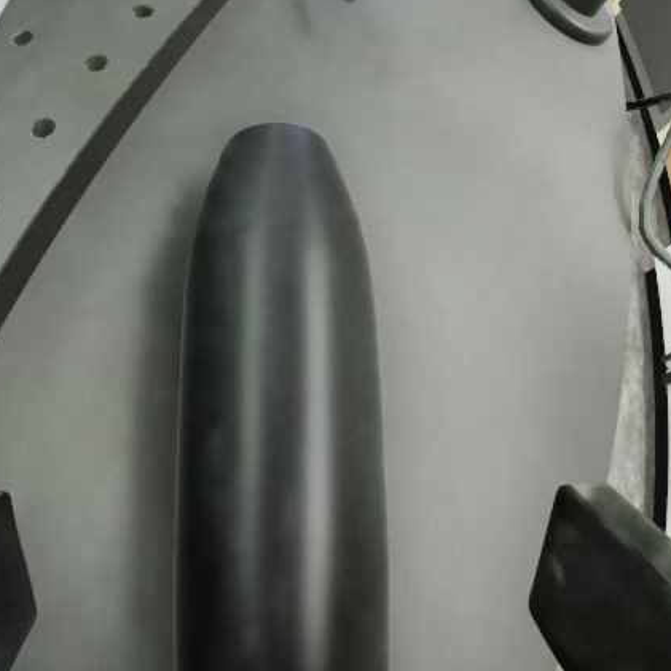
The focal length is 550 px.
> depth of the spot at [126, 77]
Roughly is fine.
~12 centimetres
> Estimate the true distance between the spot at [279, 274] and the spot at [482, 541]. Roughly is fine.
~9 centimetres
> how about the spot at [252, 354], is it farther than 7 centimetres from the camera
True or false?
true
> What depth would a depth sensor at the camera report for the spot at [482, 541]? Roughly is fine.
~13 centimetres
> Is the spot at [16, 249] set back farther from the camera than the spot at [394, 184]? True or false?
false
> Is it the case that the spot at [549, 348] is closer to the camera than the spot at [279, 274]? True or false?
false
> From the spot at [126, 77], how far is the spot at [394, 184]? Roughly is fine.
~8 centimetres
